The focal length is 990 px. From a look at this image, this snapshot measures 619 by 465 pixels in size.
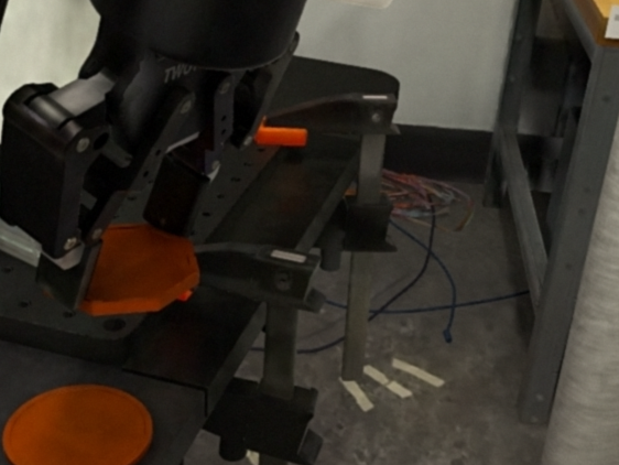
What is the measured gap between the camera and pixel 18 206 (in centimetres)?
33.9

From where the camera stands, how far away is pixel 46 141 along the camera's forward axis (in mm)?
310

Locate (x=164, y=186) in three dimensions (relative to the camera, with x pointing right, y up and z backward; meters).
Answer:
(-0.064, 0.020, -0.434)

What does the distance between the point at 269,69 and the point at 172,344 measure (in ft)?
0.570

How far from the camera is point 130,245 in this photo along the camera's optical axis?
0.434 meters

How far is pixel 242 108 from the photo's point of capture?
43.1 cm

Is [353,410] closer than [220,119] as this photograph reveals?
No

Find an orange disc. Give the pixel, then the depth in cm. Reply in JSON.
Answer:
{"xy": [76, 444], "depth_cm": 44.3}

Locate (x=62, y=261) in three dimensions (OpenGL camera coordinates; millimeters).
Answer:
(-91, -11, -365)

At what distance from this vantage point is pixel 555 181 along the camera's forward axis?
2013 mm

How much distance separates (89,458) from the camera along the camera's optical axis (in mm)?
436

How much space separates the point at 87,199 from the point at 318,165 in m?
0.175

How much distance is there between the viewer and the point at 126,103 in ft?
1.077

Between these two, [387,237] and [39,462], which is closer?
[39,462]

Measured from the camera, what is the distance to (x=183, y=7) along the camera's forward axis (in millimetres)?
308

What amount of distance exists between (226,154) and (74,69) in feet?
0.438

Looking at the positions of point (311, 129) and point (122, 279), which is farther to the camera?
point (311, 129)

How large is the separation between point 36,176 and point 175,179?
11.0cm
